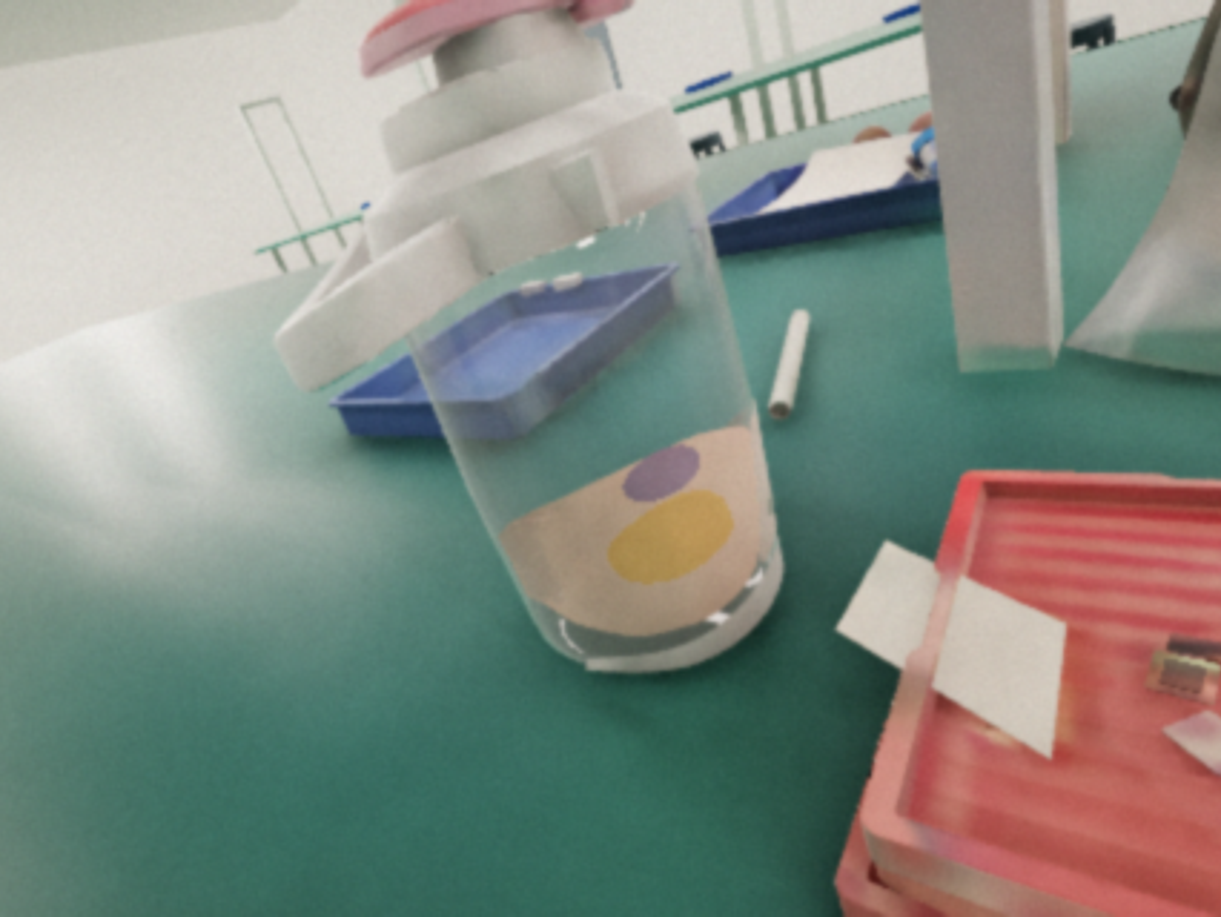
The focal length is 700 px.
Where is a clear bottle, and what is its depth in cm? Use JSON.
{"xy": [571, 451], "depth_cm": 15.4}
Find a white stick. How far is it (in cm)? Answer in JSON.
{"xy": [783, 391], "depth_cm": 28.4}
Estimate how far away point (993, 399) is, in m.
0.25
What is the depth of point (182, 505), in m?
0.45
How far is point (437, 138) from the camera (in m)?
0.14
